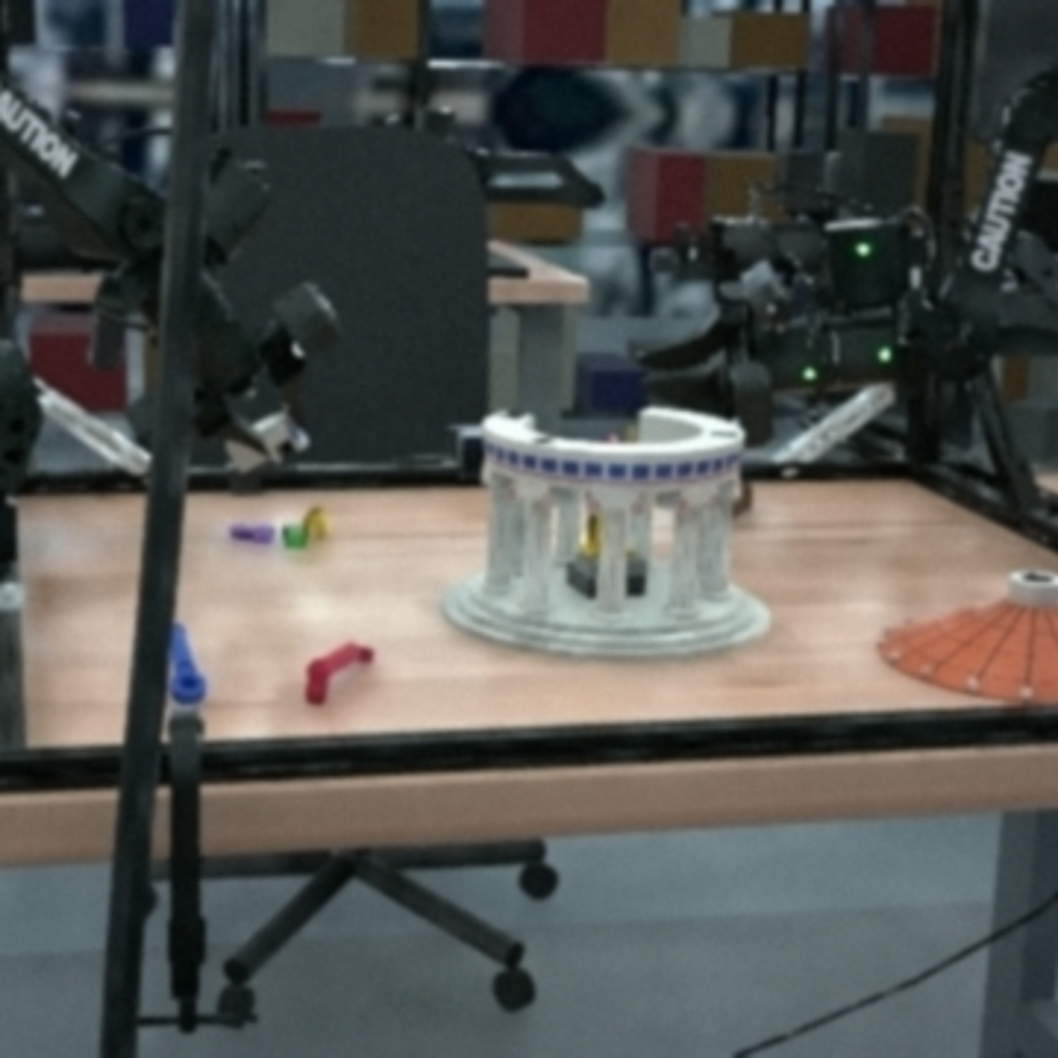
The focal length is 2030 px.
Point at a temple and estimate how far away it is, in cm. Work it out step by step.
Location: (533, 615)
Edges: (605, 444), (605, 661)
Size in pixels = 661 − 444 = 217 px
Actual size ≈ 14.4 cm
Distance = focal length × actual size ÷ size in pixels = 2030 × 14.4 ÷ 217 = 134.7 cm
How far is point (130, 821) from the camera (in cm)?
38.1
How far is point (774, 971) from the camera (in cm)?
281.0
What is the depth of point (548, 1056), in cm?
254.9
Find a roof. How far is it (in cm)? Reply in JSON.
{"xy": [1041, 665], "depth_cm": 131.4}
